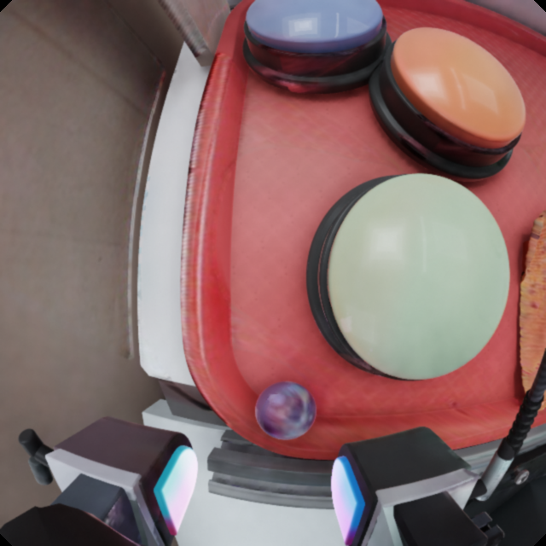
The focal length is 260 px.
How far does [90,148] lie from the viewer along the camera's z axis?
10.3cm

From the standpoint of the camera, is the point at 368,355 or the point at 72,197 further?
the point at 72,197

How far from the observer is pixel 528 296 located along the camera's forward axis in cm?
8.9

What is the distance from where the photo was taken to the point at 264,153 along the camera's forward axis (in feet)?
0.389

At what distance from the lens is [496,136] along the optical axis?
0.067m

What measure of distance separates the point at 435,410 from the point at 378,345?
0.242 ft

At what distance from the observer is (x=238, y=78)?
0.115 metres

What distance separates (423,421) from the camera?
0.324 ft

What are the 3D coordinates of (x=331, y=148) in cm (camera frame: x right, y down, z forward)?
(2.8, -6.0, 11.3)

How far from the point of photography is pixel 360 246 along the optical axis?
0.245ft

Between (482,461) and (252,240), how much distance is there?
0.550ft

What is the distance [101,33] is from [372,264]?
18.8 cm

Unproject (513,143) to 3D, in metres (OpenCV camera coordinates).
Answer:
(0.109, -0.059, 0.071)

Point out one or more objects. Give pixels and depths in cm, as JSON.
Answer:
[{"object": "purple marbled ball", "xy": [291, 417], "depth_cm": 8.9}, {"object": "light green button", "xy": [388, 267], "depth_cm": 7.0}, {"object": "orange button", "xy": [421, 70], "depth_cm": 7.0}]

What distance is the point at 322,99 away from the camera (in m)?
0.113

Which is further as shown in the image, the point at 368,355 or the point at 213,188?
the point at 213,188

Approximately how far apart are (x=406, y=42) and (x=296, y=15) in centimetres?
5.1

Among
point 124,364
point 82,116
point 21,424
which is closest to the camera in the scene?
point 21,424
